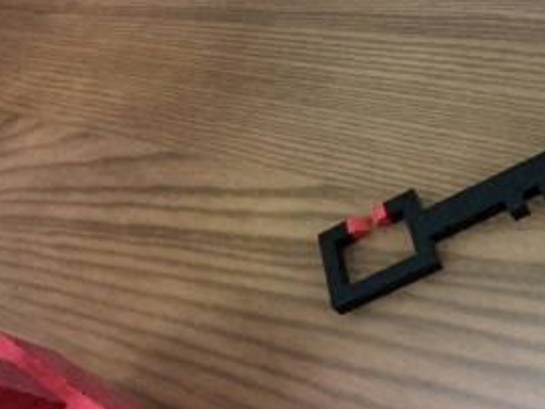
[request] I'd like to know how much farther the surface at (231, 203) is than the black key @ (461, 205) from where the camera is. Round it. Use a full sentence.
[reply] The surface at (231, 203) is more remote from the camera than the black key @ (461, 205) by 8 cm.
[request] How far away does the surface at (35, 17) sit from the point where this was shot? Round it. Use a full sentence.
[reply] Seen from the camera, the surface at (35, 17) lies at a depth of 50 cm.
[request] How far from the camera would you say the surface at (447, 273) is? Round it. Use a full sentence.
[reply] From the look of it, the surface at (447, 273) is 20 cm from the camera.
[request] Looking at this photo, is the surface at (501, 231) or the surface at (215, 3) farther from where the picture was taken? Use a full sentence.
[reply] Of the surface at (501, 231) and the surface at (215, 3), the camera is farther from the surface at (215, 3).
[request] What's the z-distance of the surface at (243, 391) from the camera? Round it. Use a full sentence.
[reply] The distance from the camera to the surface at (243, 391) is 23 cm.
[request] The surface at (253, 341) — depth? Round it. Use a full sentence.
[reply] The surface at (253, 341) has a depth from the camera of 23 cm.
